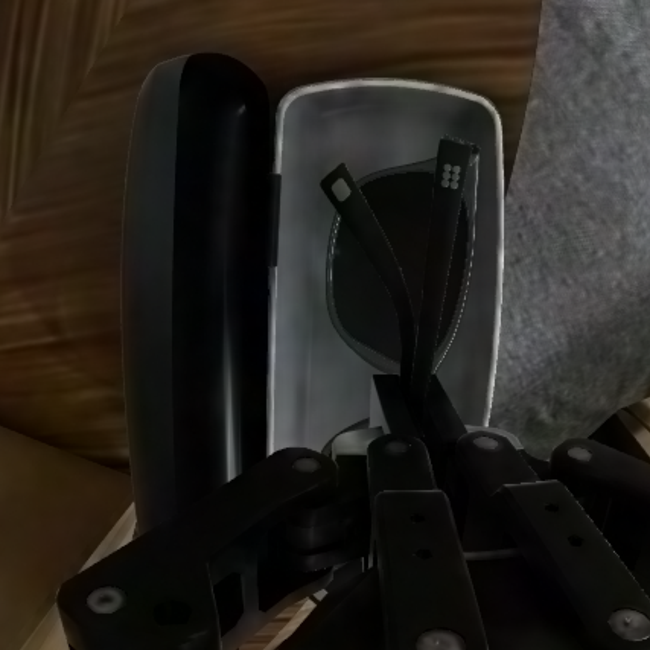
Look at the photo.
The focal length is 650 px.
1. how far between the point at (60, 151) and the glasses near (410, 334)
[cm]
Just about 12.4cm.
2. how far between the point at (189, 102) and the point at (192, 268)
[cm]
Just about 4.3cm.
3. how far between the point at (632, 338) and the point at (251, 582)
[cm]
Just about 64.1cm.
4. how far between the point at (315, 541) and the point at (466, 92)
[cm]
Just about 11.8cm.
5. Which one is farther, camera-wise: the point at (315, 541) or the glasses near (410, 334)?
The glasses near (410, 334) sits farther back.
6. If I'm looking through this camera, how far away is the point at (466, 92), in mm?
It's about 162mm away.
